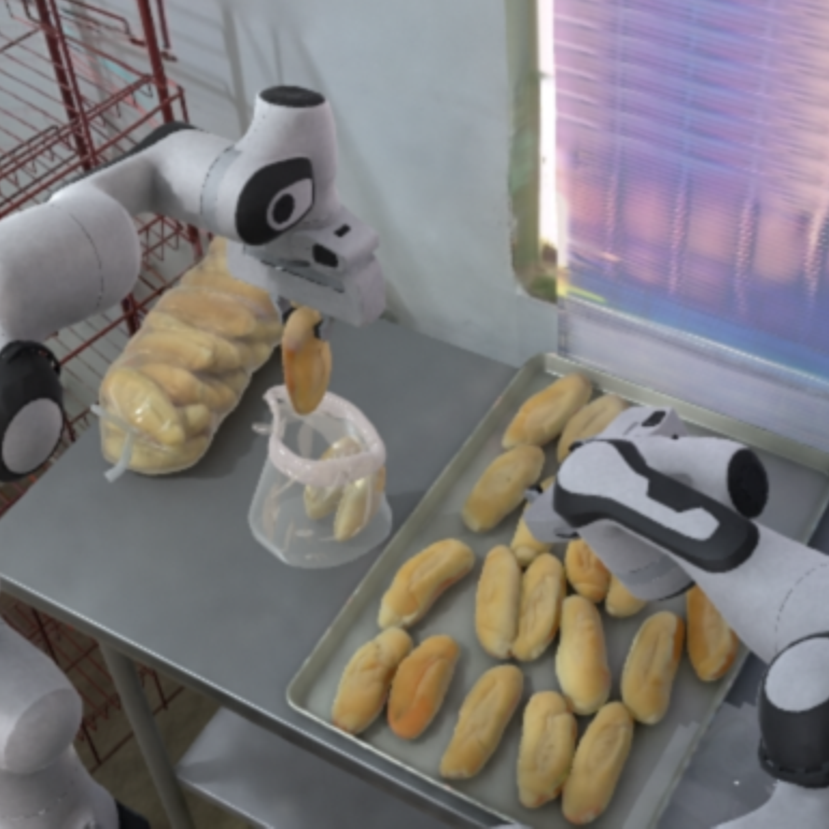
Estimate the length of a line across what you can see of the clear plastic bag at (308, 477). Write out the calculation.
Actual size ≈ 15.3 cm
Opposite edges: (260, 475), (376, 480)
Apparent size = √((376 - 260)² + (480 - 475)²) = 116 px
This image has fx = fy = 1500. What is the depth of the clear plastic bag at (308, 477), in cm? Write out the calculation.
Depth = focal length · actual size / apparent size = 1500 · 15.3 / 116 = 197.8 cm
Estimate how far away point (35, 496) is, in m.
2.085
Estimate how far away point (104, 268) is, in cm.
131.2
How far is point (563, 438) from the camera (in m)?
2.012
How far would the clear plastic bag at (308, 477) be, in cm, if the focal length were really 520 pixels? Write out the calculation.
Depth = focal length · actual size / apparent size = 520 · 15.3 / 116 = 68.6 cm
